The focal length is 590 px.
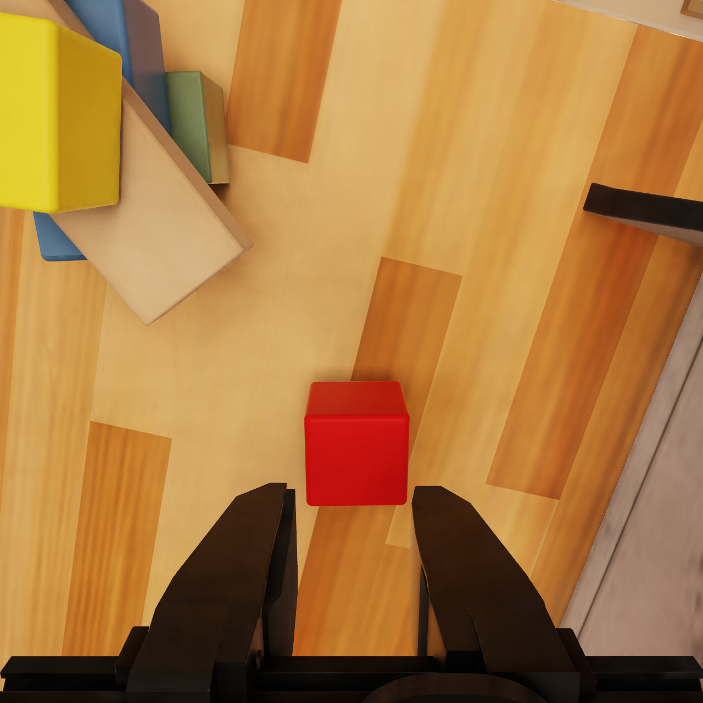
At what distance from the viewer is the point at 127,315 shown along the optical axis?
208 mm

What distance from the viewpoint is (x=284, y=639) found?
94 millimetres

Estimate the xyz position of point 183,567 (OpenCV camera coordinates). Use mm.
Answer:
(-26, 34, 93)

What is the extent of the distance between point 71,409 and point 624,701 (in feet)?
0.65

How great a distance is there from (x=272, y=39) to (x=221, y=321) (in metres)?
0.09

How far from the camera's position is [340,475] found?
17.2cm

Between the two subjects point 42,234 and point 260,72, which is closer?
point 42,234

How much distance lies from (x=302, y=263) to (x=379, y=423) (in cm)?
6.7

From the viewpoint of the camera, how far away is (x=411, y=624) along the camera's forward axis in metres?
0.11

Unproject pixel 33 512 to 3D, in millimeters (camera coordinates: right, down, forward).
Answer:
(-123, 63, 230)

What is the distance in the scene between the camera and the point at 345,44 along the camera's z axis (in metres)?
0.18

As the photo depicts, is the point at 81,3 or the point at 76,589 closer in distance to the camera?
the point at 81,3

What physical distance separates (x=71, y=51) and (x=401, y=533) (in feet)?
0.63

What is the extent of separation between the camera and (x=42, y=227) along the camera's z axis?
0.468ft

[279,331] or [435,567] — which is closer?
[435,567]

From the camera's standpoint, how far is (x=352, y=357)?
0.696 ft

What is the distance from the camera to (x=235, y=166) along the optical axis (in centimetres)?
19.4
